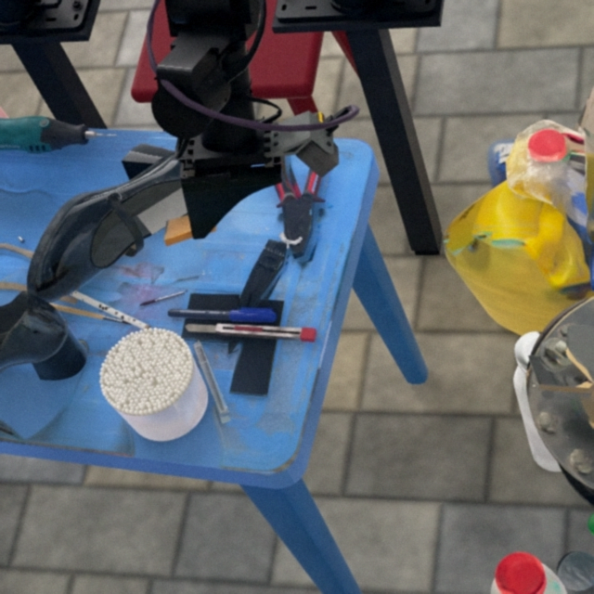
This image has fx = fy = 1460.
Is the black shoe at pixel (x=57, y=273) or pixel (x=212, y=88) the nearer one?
pixel (x=212, y=88)

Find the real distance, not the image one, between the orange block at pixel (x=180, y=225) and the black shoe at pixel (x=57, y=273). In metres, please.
0.17

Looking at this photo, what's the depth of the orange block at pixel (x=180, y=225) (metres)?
1.53

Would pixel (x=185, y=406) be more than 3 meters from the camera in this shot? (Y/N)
N

